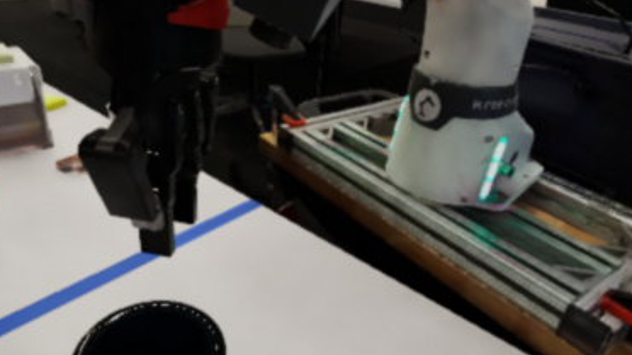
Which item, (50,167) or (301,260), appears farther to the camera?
(50,167)

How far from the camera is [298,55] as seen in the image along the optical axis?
214.6cm

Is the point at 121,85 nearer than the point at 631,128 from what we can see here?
Yes

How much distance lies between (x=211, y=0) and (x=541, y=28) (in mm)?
753

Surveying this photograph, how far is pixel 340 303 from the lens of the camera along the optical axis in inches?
20.56

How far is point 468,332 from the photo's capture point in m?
0.505

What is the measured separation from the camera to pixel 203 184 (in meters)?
0.712

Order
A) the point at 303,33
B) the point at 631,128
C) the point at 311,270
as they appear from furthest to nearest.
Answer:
the point at 631,128, the point at 311,270, the point at 303,33

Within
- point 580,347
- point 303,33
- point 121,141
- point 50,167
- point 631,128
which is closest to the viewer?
point 303,33

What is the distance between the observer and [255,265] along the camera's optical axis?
0.561 metres

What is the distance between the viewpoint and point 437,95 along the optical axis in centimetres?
54.8

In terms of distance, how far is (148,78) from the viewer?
9.53 inches

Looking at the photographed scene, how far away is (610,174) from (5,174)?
83.6cm

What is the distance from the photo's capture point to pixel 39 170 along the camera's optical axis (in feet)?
2.298

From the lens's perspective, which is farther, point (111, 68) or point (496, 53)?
point (496, 53)

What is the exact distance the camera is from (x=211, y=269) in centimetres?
54.8

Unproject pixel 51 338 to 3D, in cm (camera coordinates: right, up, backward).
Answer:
(-24.8, -15.2, -43.8)

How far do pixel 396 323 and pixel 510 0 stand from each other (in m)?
0.346

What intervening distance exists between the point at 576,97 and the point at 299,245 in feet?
1.333

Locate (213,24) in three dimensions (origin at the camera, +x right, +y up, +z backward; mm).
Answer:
(-53, 78, -244)

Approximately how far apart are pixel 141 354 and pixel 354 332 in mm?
210

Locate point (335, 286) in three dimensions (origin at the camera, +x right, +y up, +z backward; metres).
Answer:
(0.021, -0.123, -0.545)

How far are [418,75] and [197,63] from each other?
14.42 inches
